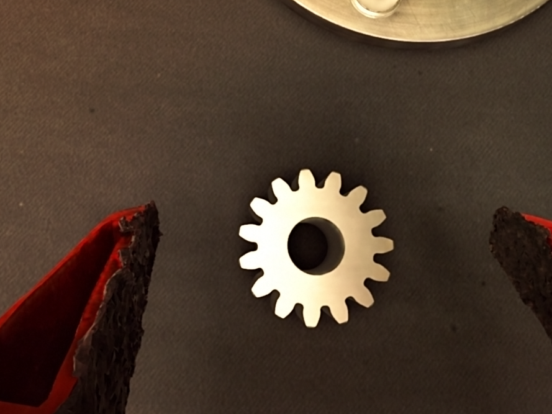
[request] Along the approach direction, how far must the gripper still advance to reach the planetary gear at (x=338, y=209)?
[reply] 2.6 centimetres
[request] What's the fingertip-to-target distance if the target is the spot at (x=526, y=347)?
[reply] 9.2 centimetres
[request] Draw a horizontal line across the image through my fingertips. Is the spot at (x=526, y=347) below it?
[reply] yes
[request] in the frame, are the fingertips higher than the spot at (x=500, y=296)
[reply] yes
